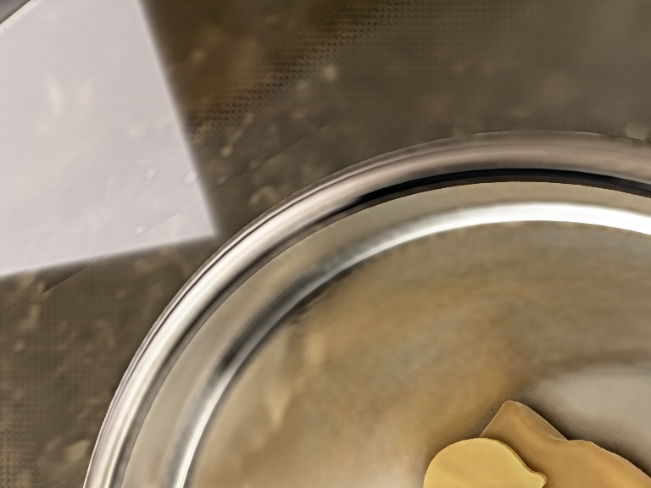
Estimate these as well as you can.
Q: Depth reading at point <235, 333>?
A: 28 centimeters.
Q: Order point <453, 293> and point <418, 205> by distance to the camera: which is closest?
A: Point <418, 205>.
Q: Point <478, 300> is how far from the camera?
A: 32 centimeters.
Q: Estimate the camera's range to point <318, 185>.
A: 25 centimeters.
